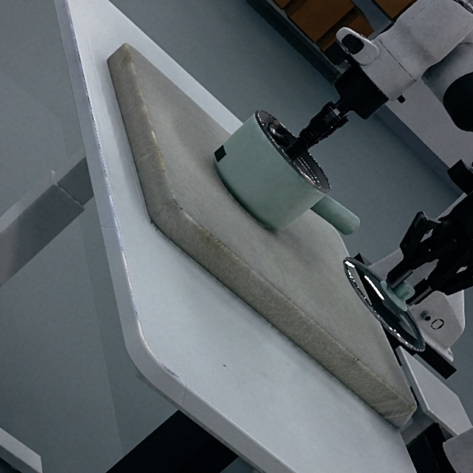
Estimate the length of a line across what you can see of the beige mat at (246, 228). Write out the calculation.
Physical size ≈ 55.2 cm
Edge pixels: (121, 115), (401, 369)
Size in pixels = sqrt((401 - 121)^2 + (369 - 115)^2) = 378 px
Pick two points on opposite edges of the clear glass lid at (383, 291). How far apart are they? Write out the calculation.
Physical size ≈ 13.2 cm
Edge pixels: (348, 256), (419, 326)
Size in pixels = sqrt((419 - 348)^2 + (326 - 256)^2) = 100 px
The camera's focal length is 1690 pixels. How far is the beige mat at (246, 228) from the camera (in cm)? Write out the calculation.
Distance = focal length * physical size / size in pixels = 1690 * 55.2 / 378 = 246.8 cm
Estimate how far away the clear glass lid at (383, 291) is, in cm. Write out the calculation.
Distance = focal length * physical size / size in pixels = 1690 * 13.2 / 100 = 223.1 cm
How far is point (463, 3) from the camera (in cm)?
243.5
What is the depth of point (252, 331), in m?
2.189
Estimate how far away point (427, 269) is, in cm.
283.6
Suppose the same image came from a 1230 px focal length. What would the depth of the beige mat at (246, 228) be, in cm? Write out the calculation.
Distance = focal length * physical size / size in pixels = 1230 * 55.2 / 378 = 179.6 cm
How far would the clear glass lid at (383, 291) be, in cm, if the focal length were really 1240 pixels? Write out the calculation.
Distance = focal length * physical size / size in pixels = 1240 * 13.2 / 100 = 163.7 cm
